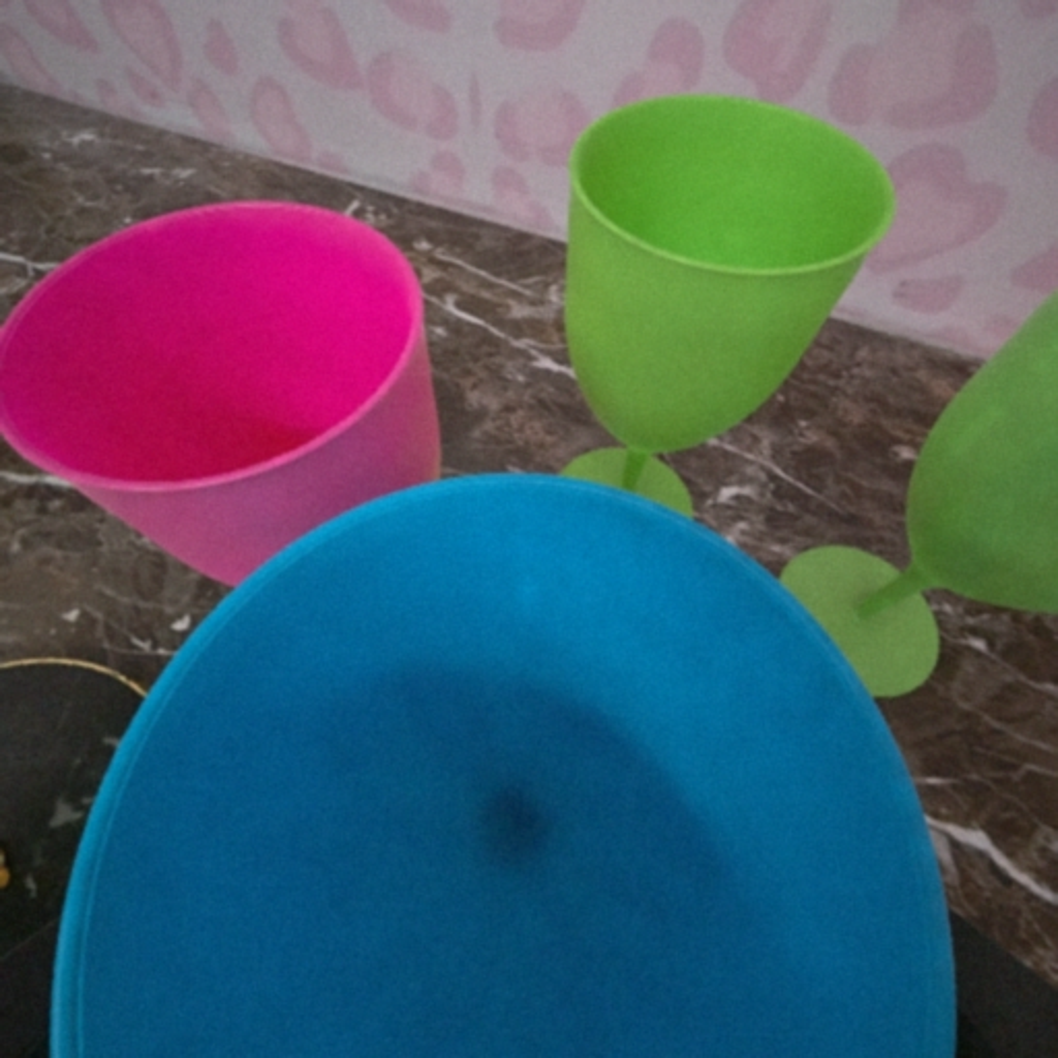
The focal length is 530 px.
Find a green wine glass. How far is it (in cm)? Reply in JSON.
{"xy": [707, 331], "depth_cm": 13.3}
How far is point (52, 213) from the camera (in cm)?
40.0
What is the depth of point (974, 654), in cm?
24.5
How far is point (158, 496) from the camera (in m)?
0.09
